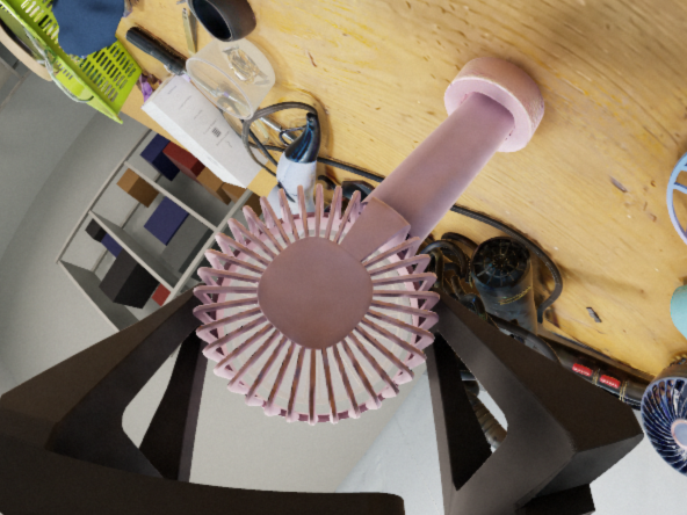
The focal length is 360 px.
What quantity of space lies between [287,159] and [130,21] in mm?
243

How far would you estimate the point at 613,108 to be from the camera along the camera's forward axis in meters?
0.108

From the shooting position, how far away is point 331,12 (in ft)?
0.528

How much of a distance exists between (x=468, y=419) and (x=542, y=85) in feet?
0.433

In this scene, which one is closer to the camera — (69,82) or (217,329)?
(217,329)

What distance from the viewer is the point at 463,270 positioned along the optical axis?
0.916 ft

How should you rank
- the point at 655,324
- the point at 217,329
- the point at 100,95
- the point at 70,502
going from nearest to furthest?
the point at 70,502 → the point at 217,329 → the point at 655,324 → the point at 100,95

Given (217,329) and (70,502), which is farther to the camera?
(217,329)

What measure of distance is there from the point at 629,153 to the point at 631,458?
1.241 ft

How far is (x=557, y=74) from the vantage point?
11.5cm

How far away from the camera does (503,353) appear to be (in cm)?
7.0

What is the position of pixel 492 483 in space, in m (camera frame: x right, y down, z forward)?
(0.033, 0.048, 0.063)

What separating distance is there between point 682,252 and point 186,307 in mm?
220

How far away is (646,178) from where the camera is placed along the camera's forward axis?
0.119 m

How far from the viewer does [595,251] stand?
187 mm

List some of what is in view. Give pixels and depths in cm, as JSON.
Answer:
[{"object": "clear plastic cup", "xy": [241, 64], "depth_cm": 22.1}, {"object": "green plastic basket", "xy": [107, 100], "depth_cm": 36.8}, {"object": "pink handle cover", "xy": [419, 190], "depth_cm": 11.4}, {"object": "pink handheld fan", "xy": [332, 280], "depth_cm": 9.3}]

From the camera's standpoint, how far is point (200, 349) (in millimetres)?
102

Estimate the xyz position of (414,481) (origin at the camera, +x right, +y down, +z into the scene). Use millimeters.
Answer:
(213, 648, 901)
